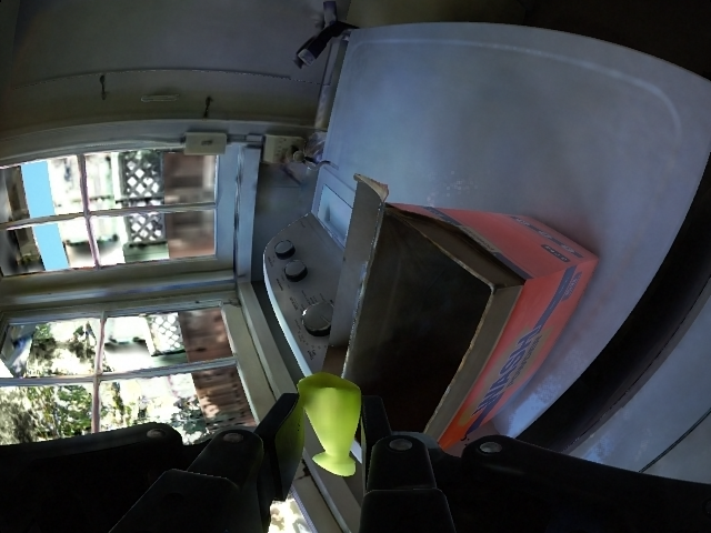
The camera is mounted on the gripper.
please estimate depth for the point at [367, 332]
In inches, please. A rough figure will do. Answer in a sentence.
=> In this image, the depth of the point at [367, 332] is roughly 11 inches.
distance from camera to the yellow-green utensil at [332, 415], in inches? A rough figure will do. Answer in a sentence.
=> In camera coordinates, the yellow-green utensil at [332, 415] has a depth of 4 inches.
What's the camera's distance to the detergent box at [429, 347], in inches? A rough figure will do. Answer in a sentence.
=> The detergent box at [429, 347] is at a depth of 14 inches.
How far away from the viewer does the point at [416, 224] sit, in inches? A rough figure will do. Answer in a sentence.
=> The z-distance from the camera to the point at [416, 224] is 7 inches.
Q: distance between the detergent box at [429, 347] and the yellow-green utensil at [332, 415], in inches? A rough figure will do. Answer in a sentence.
=> In the real scene, the detergent box at [429, 347] and the yellow-green utensil at [332, 415] are separated by 11 inches, point to point.
How far is it from the point at [370, 275] over to the point at [308, 222], in inches? A rough figure will do. Answer in a sentence.
=> The direct distance between the point at [370, 275] and the point at [308, 222] works out to 23 inches.
